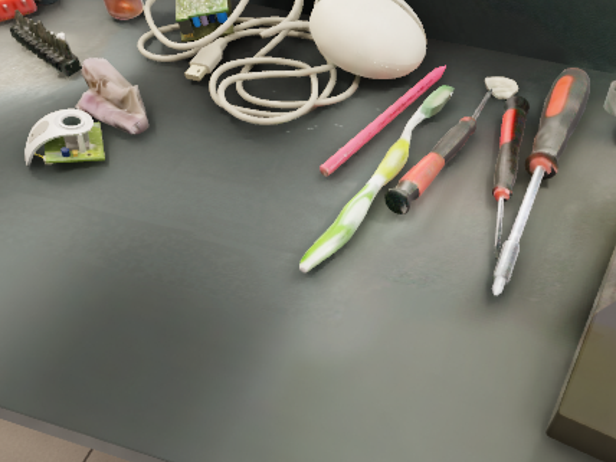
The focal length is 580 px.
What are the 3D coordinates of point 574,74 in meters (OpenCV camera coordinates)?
(0.193, -0.112, 0.412)

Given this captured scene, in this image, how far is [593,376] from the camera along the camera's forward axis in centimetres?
25.3

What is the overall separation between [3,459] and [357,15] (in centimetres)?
103.5

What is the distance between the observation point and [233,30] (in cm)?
51.1

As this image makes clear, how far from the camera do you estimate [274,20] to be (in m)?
0.525

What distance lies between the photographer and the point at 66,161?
42.2 centimetres

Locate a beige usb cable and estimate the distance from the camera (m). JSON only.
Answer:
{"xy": [202, 51], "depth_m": 0.500}

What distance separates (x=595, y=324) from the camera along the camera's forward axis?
0.272 meters

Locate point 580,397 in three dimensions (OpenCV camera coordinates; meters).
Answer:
(0.126, 0.077, 0.247)

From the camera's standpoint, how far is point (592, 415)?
0.789ft

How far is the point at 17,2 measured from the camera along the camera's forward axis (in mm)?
565

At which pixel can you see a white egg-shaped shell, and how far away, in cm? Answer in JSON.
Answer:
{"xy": [361, 29], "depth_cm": 42.6}

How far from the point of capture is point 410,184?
1.202 ft
